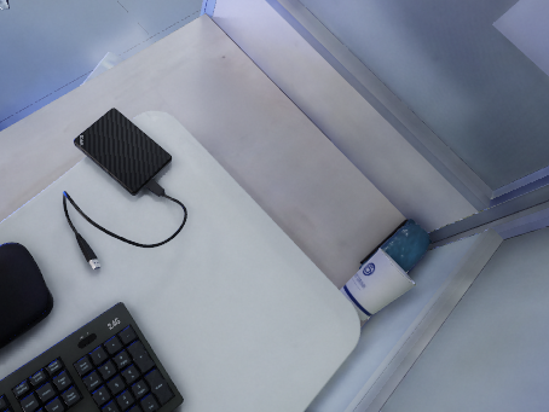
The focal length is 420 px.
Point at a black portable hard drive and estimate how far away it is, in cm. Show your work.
Location: (117, 150)
Edge pixels: (92, 124), (154, 177)
Size in the image = sqrt((154 - 92)^2 + (177 - 124)^2) = 82 px
Physical size: about 11.7 cm
Distance from the camera = focal length * physical size / size in the image = 420 * 11.7 / 82 = 59.9 cm
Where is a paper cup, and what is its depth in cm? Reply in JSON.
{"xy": [371, 279], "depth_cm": 59.6}
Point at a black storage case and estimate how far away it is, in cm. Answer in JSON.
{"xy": [9, 285], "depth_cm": 48.3}
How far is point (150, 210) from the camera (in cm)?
58.2
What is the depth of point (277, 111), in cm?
75.5
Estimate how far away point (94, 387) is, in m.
0.473
